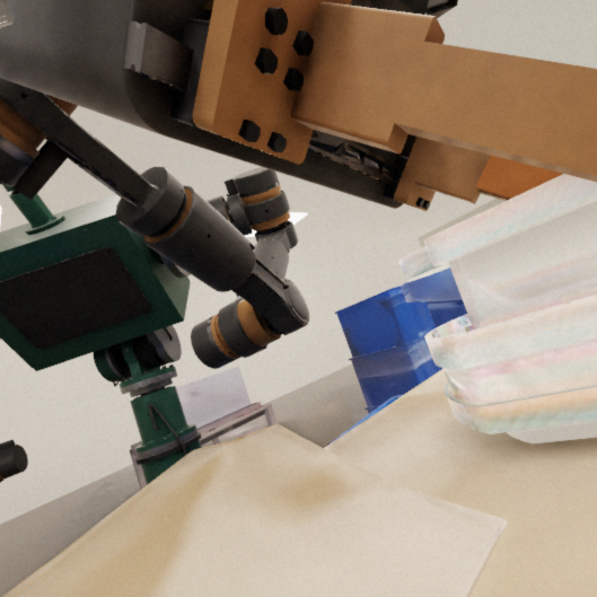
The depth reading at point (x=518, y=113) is 56 millimetres.
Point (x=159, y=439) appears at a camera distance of 805 millimetres.
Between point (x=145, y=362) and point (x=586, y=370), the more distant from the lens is point (x=145, y=362).
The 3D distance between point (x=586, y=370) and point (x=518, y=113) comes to 46 millimetres.
